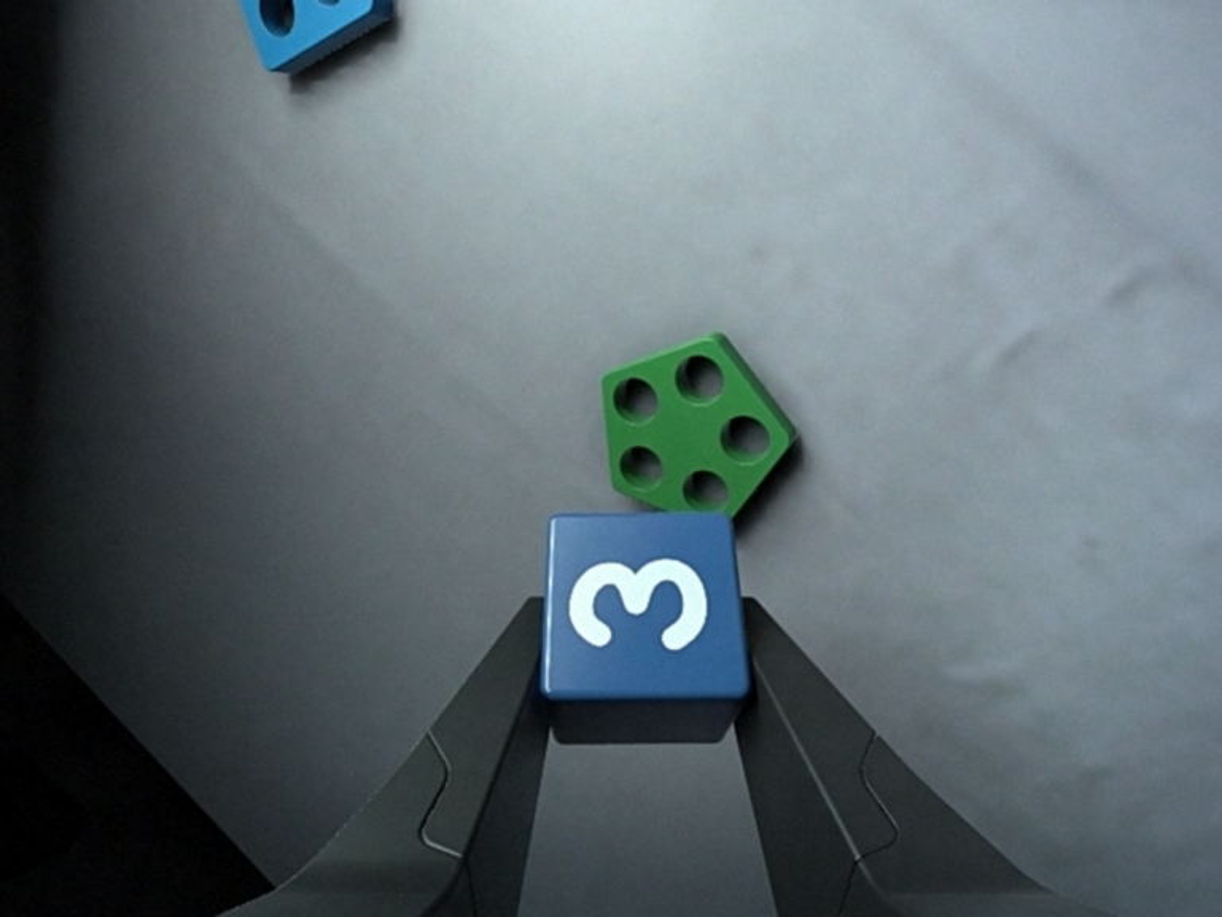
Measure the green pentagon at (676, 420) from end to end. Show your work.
True size ≈ 4.8 cm
Edges: (631, 361), (742, 507)
Size in pixels = √((742 - 631)² + (507 - 361)²) = 183 px
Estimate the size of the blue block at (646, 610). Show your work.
True size ≈ 3.8 cm
Edges: (646, 512), (646, 743)
Size in pixels = 743 - 512 = 231 px
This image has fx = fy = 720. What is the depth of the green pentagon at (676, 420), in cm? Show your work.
Depth = focal length × true size / size in pixels = 720 × 4.8 / 183 = 18.9 cm
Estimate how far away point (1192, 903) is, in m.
0.186
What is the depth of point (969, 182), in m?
0.153
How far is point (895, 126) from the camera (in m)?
0.155
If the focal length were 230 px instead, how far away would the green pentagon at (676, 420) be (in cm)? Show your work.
Depth = focal length × true size / size in pixels = 230 × 4.8 / 183 = 6.0 cm
